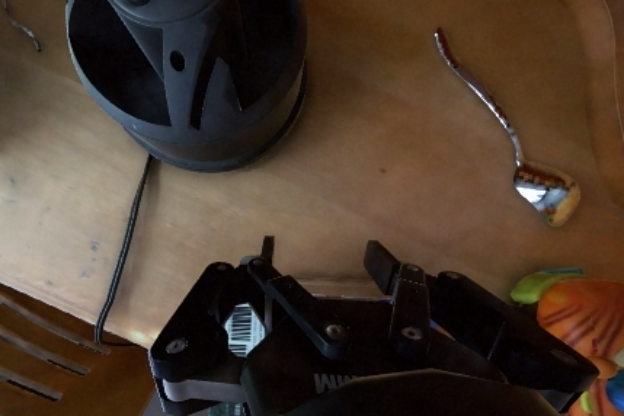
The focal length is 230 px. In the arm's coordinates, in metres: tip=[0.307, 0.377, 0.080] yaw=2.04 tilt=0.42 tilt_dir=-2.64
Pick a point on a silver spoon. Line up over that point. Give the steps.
Silver spoon: at (533, 176)
Going straight down, the gripper lands at: (311, 246)
Error right in the image ~ 0.187 m
Error up in the image ~ 0.068 m
Image right, in the arm's axes = (cos(yaw), sin(yaw)) = (cos(2.04), sin(2.04)) = (-0.452, 0.892)
Image up, in the arm's axes = (-sin(yaw), cos(yaw)) = (-0.892, -0.452)
Move = error right * image right + error up * image up = 0.187 * (-0.452, 0.892) + 0.068 * (-0.892, -0.452) = (-0.145, 0.136) m
New position = tip + move = (0.307, 0.377) + (-0.145, 0.136) = (0.162, 0.513) m
Distance to move = sqrt((-0.145)**2 + 0.136**2) = 0.199 m
Lined up to begin with (within 0.02 m)? 0.199 >= 0.02, so no
